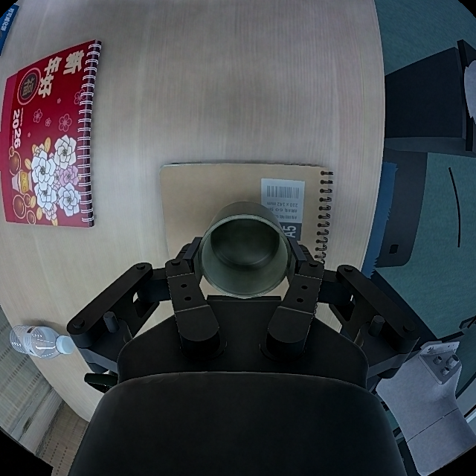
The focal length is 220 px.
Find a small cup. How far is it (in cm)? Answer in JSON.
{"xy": [240, 251], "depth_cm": 16.8}
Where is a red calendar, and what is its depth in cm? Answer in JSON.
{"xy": [50, 152], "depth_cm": 17.2}
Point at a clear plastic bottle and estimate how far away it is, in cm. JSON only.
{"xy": [36, 343], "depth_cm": 23.6}
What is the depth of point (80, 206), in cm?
19.7
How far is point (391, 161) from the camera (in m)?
0.68
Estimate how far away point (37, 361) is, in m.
0.35
